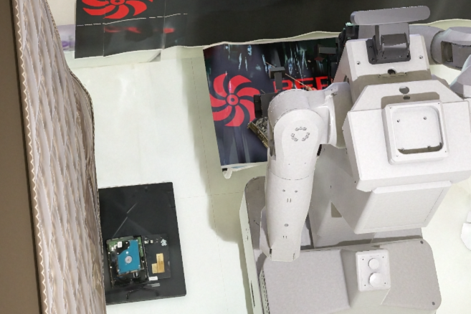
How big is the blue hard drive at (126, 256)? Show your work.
Real size ≈ 11.9 cm
Opposite edges: (125, 240), (129, 278)
Apparent size = √((129 - 125)² + (278 - 240)²) = 38 px
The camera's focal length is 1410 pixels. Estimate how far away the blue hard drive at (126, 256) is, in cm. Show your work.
Depth = focal length · real size / apparent size = 1410 · 11.9 / 38 = 441.6 cm
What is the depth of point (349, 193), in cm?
340.4
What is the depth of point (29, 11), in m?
3.38
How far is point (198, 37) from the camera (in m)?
4.41
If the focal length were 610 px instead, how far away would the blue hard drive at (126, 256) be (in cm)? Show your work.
Depth = focal length · real size / apparent size = 610 · 11.9 / 38 = 191.0 cm
